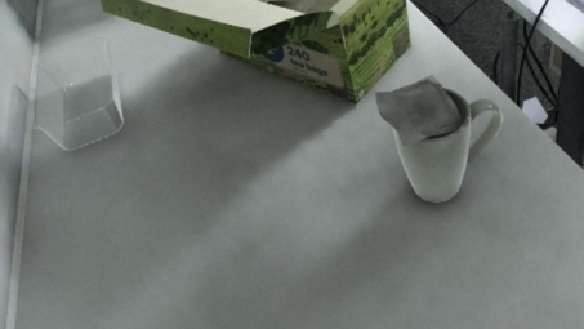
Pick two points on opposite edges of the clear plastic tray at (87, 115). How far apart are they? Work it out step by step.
Actual size ≈ 11.9 cm
Edges: (30, 105), (118, 86)
Size in pixels = √((118 - 30)² + (105 - 86)²) = 90 px
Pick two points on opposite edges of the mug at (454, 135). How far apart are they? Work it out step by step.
Actual size ≈ 10.6 cm
Edges: (407, 175), (495, 103)
Size in pixels = √((495 - 407)² + (175 - 103)²) = 114 px
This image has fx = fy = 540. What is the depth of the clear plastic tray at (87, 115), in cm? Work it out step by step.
Distance = focal length · actual size / size in pixels = 540 · 11.9 / 90 = 71.4 cm
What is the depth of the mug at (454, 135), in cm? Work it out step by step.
Distance = focal length · actual size / size in pixels = 540 · 10.6 / 114 = 50.2 cm
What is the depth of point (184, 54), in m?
0.822
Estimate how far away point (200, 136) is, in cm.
68.1
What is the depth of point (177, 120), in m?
0.712
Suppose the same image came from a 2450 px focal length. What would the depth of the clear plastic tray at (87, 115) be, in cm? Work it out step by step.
Distance = focal length · actual size / size in pixels = 2450 · 11.9 / 90 = 323.9 cm
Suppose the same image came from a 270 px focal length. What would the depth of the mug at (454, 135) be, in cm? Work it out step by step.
Distance = focal length · actual size / size in pixels = 270 · 10.6 / 114 = 25.1 cm
